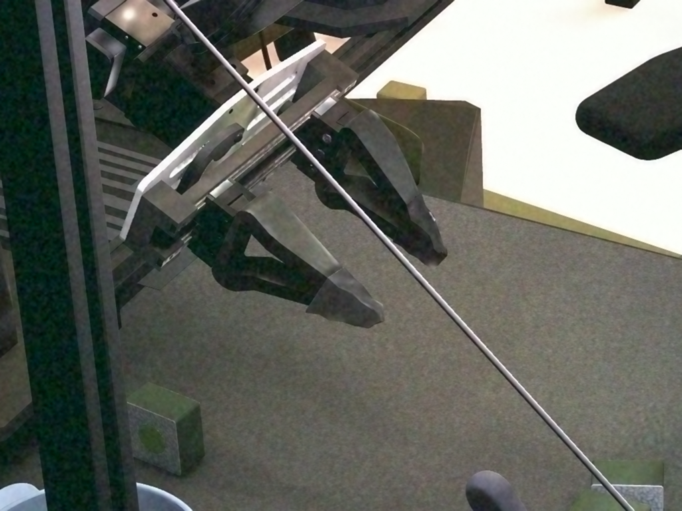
The green block at (x=163, y=413) appears at a camera distance of 143 cm.
Ranking the spot at (x=381, y=225) and the spot at (x=549, y=350) by depth, the farther comes out as the spot at (x=549, y=350).
The green block at (x=163, y=413) lies at a distance from the spot at (x=549, y=350) of about 24 cm.
The spot at (x=28, y=466) has a depth from the camera of 146 cm.
Looking through the camera, the spot at (x=369, y=143) is about 128 cm away.
Of the spot at (x=425, y=330) and the spot at (x=340, y=207), the one nearer the lens is the spot at (x=340, y=207).
Measured point to point, the spot at (x=28, y=466) and the spot at (x=381, y=225) are 28 cm apart.
The camera sees the spot at (x=332, y=490) at a depth of 143 cm.
